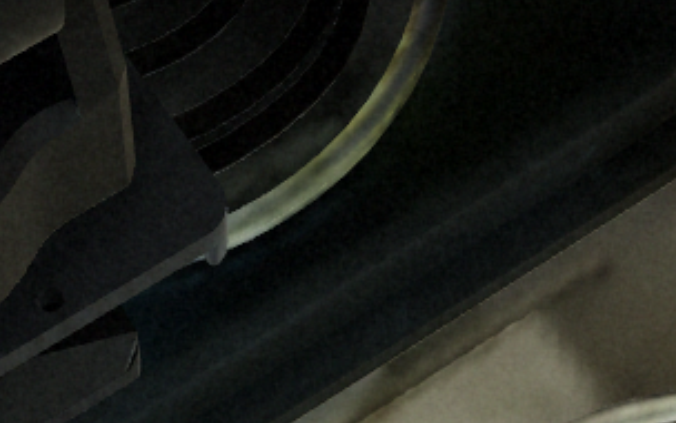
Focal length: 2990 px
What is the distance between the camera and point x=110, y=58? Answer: About 0.392 metres.
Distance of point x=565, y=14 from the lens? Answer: About 0.643 metres.
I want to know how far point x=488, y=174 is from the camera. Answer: About 0.628 metres.
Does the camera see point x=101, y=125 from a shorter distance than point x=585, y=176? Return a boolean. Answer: True
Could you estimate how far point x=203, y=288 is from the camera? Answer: About 0.614 metres.
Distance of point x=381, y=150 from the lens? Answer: About 0.628 metres.
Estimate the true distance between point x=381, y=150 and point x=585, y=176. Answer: About 0.051 metres.
